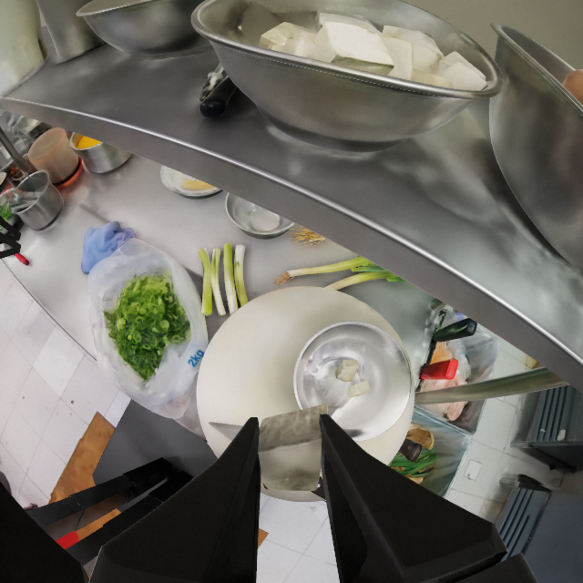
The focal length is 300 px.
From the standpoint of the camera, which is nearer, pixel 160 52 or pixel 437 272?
pixel 437 272

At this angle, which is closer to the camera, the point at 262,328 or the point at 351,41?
the point at 351,41

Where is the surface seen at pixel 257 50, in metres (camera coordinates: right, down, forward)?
(-0.012, -0.085, 0.080)

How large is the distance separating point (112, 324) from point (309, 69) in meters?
0.64

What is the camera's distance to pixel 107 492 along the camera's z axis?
49.2cm

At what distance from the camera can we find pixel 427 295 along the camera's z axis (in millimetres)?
655

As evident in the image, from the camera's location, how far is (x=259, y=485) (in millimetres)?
86

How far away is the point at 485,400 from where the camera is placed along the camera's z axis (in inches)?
30.21

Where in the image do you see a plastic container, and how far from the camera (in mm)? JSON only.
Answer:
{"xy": [44, 155], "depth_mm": 564}

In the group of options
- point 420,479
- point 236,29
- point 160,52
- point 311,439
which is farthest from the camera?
point 420,479

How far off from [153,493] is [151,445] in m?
0.37

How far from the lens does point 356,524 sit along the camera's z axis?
0.233 ft

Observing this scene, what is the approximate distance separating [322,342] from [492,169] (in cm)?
32.0

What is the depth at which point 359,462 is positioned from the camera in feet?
0.21

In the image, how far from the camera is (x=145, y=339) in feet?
1.71

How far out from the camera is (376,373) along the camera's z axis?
464 mm

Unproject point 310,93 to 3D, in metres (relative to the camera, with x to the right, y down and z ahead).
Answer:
(0.007, -0.078, 0.098)

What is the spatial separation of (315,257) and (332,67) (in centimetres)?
59.2
